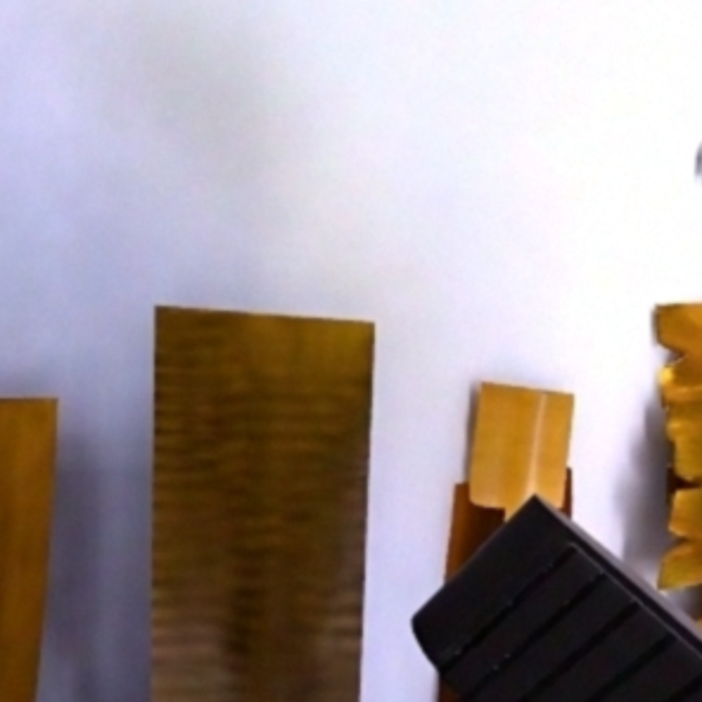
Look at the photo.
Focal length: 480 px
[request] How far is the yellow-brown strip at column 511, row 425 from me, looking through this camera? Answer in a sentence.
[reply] The z-distance from the camera to the yellow-brown strip at column 511, row 425 is 4.3 inches.
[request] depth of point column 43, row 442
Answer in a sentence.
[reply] Point column 43, row 442 has a depth from the camera of 2.9 inches.
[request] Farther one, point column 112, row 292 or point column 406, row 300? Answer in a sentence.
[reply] Of point column 112, row 292 and point column 406, row 300, the one sitting further away is point column 406, row 300.
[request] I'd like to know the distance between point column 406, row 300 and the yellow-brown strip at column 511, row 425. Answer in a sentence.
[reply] distance from point column 406, row 300 to the yellow-brown strip at column 511, row 425 is roughly 1.4 inches
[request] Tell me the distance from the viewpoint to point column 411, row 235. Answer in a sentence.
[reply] Point column 411, row 235 appears at a camera distance of 4.3 inches.
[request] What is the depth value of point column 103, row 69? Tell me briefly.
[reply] Point column 103, row 69 sits 3.6 inches from the camera.
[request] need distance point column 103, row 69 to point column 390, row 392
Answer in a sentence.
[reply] The estimated distance from point column 390, row 392 to point column 103, row 69 is 3.2 inches.
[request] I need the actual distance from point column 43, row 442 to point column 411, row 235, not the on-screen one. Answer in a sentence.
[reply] The Euclidean distance from point column 43, row 442 to point column 411, row 235 measures 3.3 inches.
